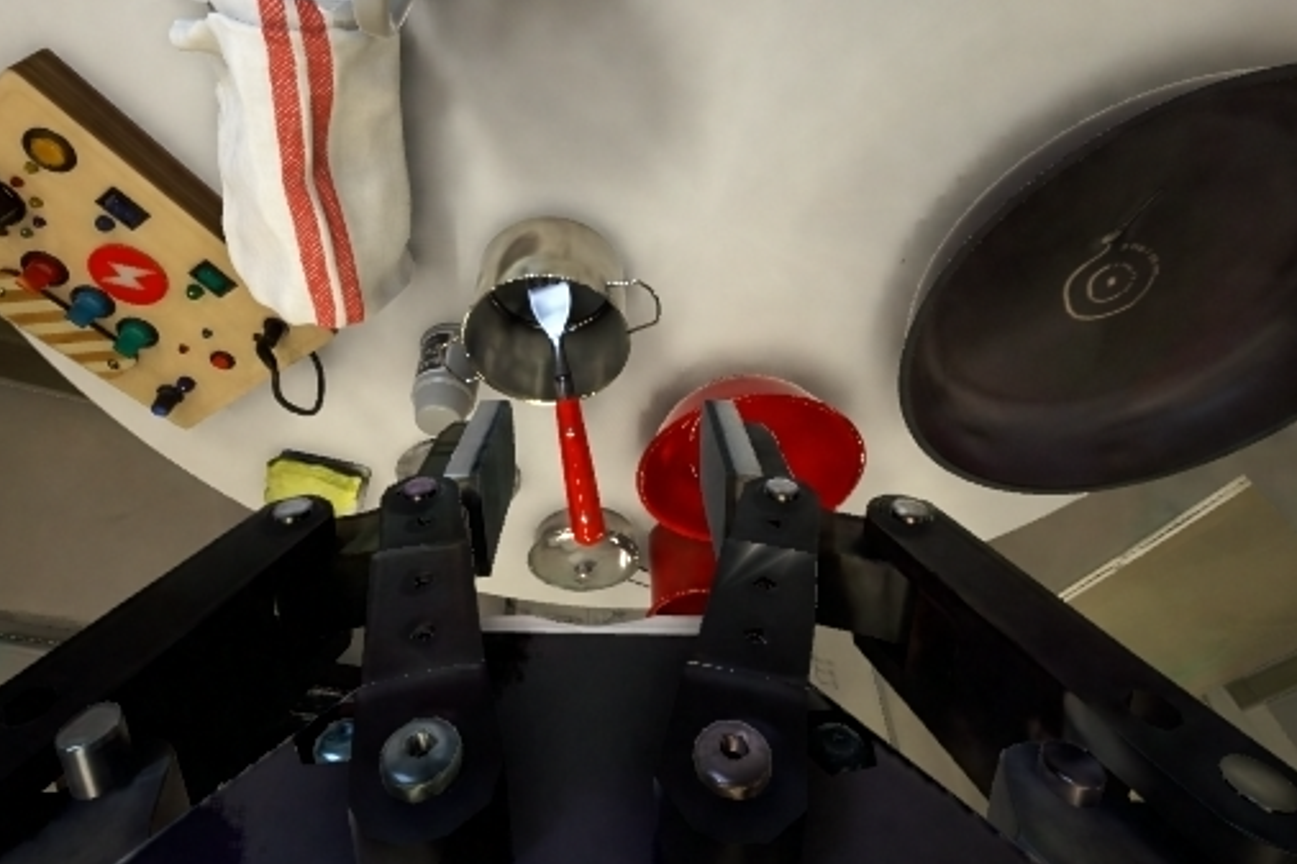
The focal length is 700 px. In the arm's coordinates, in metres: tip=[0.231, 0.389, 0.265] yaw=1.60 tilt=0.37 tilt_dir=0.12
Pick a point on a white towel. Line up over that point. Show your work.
White towel: at (326, 144)
Where the gripper would land: (597, 56)
Offset right in the picture ≈ -0.125 m
Offset up in the picture ≈ -0.018 m
Picture right, in the arm's axes = (cos(yaw), sin(yaw)) = (cos(1.60), sin(1.60)) = (-0.029, 1.000)
Picture up, in the arm's axes = (-sin(yaw), cos(yaw)) = (-1.000, -0.029)
Move = offset right × picture right + offset up × picture up = -0.125 × (-0.029, 1.000) + (-0.018) × (-1.000, -0.029) = (0.022, -0.124) m
Goal = tip + move = (0.231, 0.389) + (0.022, -0.124) = (0.253, 0.265) m
Distance to move = √(0.022² + (-0.124)²) = 0.126 m
Lined up before moving (within 0.02 m)? 0.126 ≥ 0.02, so no
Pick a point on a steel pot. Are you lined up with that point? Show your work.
Steel pot: at (495, 326)
Where the gripper would land: (597, 56)
Offset right in the picture ≈ -0.068 m
Offset up in the picture ≈ -0.159 m
Picture right, in the arm's axes = (cos(yaw), sin(yaw)) = (cos(1.60), sin(1.60)) = (-0.029, 1.000)
Picture up, in the arm's axes = (-sin(yaw), cos(yaw)) = (-1.000, -0.029)
Move = offset right × picture right + offset up × picture up = -0.068 × (-0.029, 1.000) + (-0.159) × (-1.000, -0.029) = (0.161, -0.063) m
Goal = tip + move = (0.231, 0.389) + (0.161, -0.063) = (0.392, 0.326) m
Distance to move = √(0.161² + (-0.063)²) = 0.173 m
Lined up (within 0.02 m)? 0.173 ≥ 0.02, so no
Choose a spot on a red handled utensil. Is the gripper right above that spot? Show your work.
Red handled utensil: at (549, 319)
Where the gripper would land: (597, 56)
Offset right in the picture ≈ -0.032 m
Offset up in the picture ≈ -0.140 m
Picture right, in the arm's axes = (cos(yaw), sin(yaw)) = (cos(1.60), sin(1.60)) = (-0.029, 1.000)
Picture up, in the arm's axes = (-sin(yaw), cos(yaw)) = (-1.000, -0.029)
Move = offset right × picture right + offset up × picture up = -0.032 × (-0.029, 1.000) + (-0.140) × (-1.000, -0.029) = (0.141, -0.028) m
Goal = tip + move = (0.231, 0.389) + (0.141, -0.028) = (0.372, 0.361) m
Distance to move = √(0.141² + (-0.028)²) = 0.144 m
Lined up (within 0.02 m)? 0.144 ≥ 0.02, so no
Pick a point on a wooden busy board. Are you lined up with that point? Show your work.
Wooden busy board: at (88, 201)
Where the gripper would land: (597, 56)
Offset right in the picture ≈ -0.268 m
Offset up in the picture ≈ -0.061 m
Picture right, in the arm's axes = (cos(yaw), sin(yaw)) = (cos(1.60), sin(1.60)) = (-0.029, 1.000)
Picture up, in the arm's axes = (-sin(yaw), cos(yaw)) = (-1.000, -0.029)
Move = offset right × picture right + offset up × picture up = -0.268 × (-0.029, 1.000) + (-0.061) × (-1.000, -0.029) = (0.069, -0.266) m
Goal = tip + move = (0.231, 0.389) + (0.069, -0.266) = (0.300, 0.123) m
Distance to move = √(0.069² + (-0.266)²) = 0.275 m
Lined up (within 0.02 m)? 0.275 ≥ 0.02, so no
